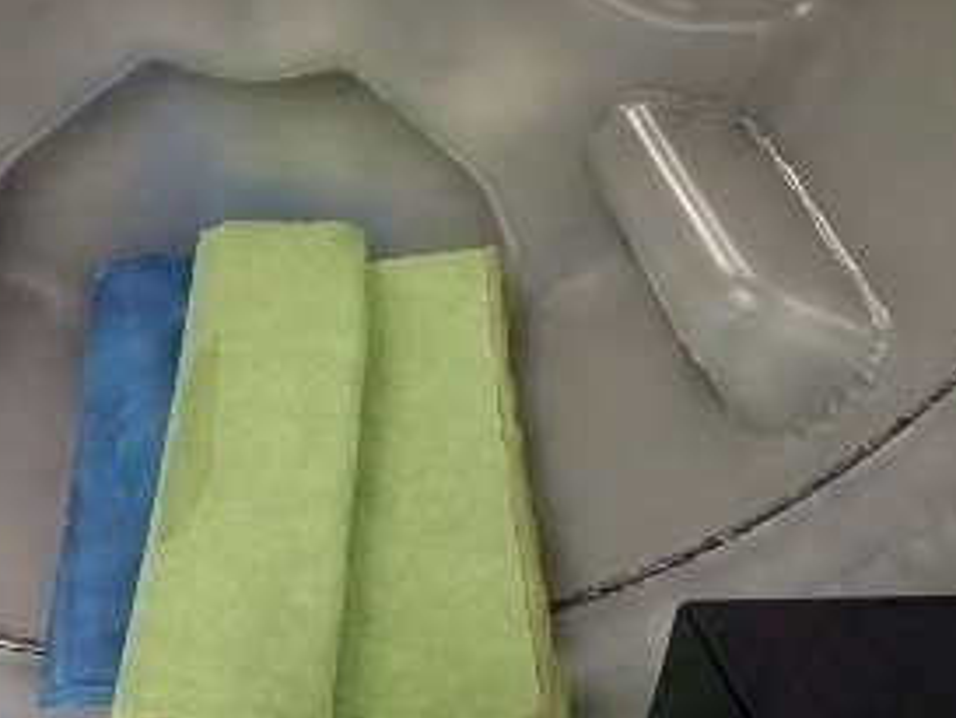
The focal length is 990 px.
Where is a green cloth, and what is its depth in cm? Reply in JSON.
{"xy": [302, 576], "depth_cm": 15.5}
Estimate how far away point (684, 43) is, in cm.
19.0
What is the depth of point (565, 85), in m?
0.195
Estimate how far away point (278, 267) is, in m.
0.197
